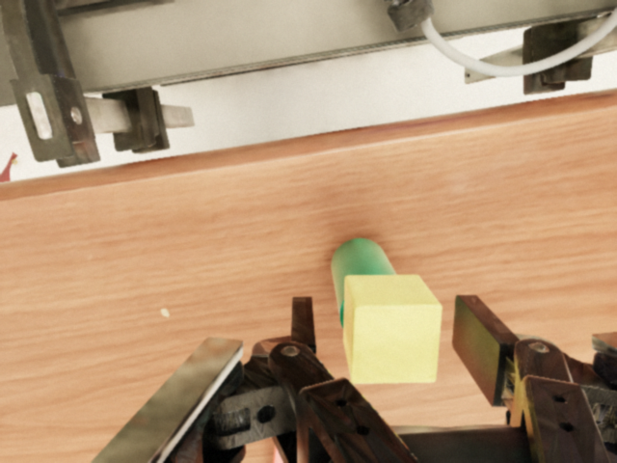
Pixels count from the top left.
Input: I'd like the distance from the camera to the yellow box at (393,342). Use inches.
Output: 5.8
Input: What's the distance from my viewpoint to the surface at (335,421), in inches?
Output: 3.4
Input: What is the Euclidean distance between the surface at (372,253) and the yellow box at (393,342), in inches?
Output: 2.6
Input: Which one is closer up, the surface at (55,392) or the surface at (396,307)?
Output: surface at (396,307)
